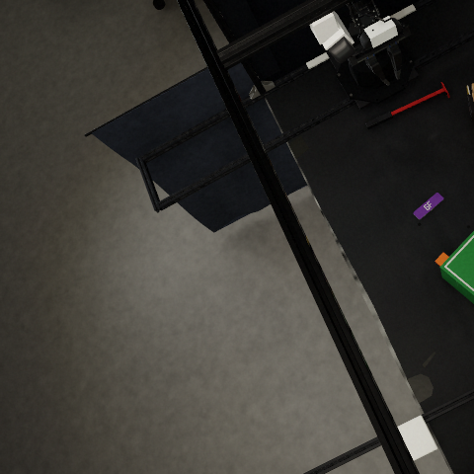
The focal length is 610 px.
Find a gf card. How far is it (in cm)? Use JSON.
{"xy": [438, 199], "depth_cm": 156.8}
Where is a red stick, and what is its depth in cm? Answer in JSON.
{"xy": [374, 123], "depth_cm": 167.4}
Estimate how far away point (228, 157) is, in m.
2.087
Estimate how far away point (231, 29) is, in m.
1.582
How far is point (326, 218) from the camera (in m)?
1.636
